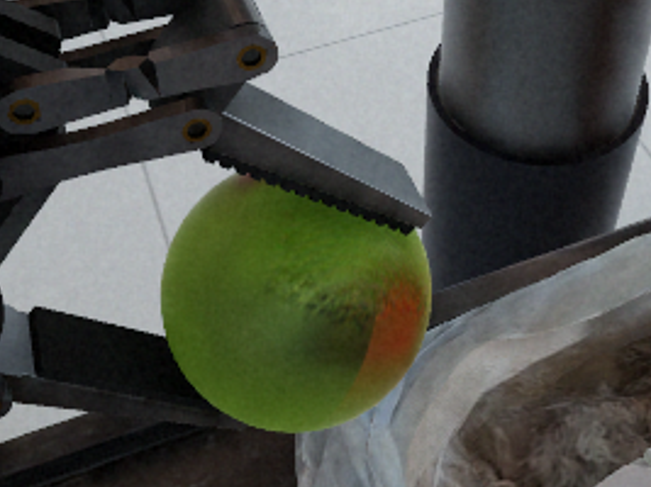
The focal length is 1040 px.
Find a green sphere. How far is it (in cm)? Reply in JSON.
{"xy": [247, 271], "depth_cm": 23.9}
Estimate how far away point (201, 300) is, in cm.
24.3
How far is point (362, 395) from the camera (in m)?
0.248
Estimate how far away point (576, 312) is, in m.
0.521
